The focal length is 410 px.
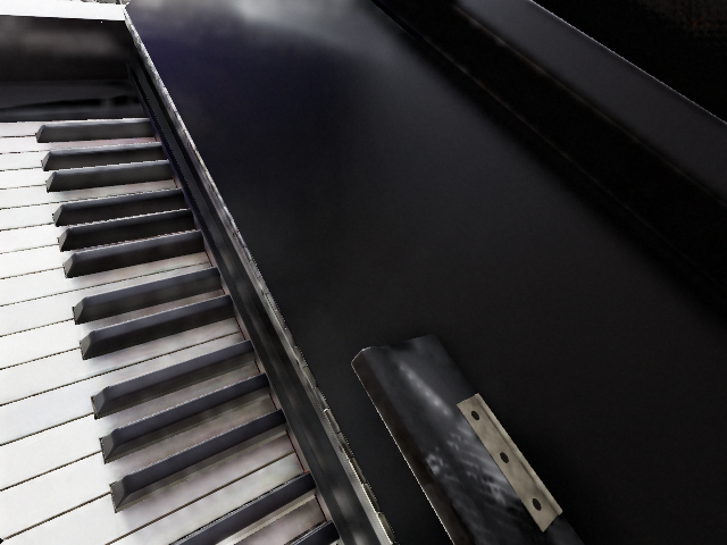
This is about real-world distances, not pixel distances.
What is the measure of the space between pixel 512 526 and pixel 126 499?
0.19 m

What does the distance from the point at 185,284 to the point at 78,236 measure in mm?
88

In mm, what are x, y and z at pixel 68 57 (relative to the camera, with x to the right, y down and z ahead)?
(-306, -223, 425)

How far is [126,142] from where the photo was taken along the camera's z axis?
15.72 inches

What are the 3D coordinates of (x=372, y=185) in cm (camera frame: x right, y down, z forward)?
(0.5, -4.8, 22.9)

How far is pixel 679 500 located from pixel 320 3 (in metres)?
0.33

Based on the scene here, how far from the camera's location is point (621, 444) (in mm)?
151

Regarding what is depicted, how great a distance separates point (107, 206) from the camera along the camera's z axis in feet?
1.07

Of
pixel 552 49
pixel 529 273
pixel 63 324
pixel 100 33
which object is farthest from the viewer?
pixel 100 33

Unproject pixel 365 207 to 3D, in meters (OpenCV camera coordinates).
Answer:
(0.001, -0.036, 0.227)

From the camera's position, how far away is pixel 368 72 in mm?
252

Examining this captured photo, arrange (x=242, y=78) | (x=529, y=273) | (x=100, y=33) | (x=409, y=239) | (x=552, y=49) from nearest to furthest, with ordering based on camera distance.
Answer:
(x=552, y=49)
(x=529, y=273)
(x=409, y=239)
(x=242, y=78)
(x=100, y=33)

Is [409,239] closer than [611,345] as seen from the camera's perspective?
No

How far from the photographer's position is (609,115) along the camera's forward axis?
139mm

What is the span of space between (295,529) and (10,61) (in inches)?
19.72

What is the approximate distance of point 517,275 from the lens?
183 millimetres

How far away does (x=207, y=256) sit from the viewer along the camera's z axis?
0.34 m

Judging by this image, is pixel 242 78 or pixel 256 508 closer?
pixel 256 508

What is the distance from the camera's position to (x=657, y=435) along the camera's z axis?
14.7 cm

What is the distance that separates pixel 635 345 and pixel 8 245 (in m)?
0.39

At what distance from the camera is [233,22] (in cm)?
32.7

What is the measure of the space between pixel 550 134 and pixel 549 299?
0.242 feet
